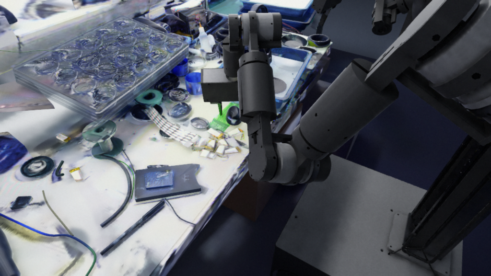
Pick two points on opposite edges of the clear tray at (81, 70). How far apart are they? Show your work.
Real span ~ 41.8 cm
Edge pixels: (38, 85), (186, 42)
Span in the image = sqrt((186 - 38)**2 + (85 - 42)**2) = 154 px
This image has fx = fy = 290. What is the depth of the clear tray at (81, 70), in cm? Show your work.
Depth = focal length * real span / span in the image = 290 * 41.8 / 154 = 78.7 cm
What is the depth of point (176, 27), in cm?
118.9
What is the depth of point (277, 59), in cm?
108.1
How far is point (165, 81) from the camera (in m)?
0.96
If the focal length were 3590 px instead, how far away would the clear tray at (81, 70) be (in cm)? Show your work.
Depth = focal length * real span / span in the image = 3590 * 41.8 / 154 = 974.4 cm
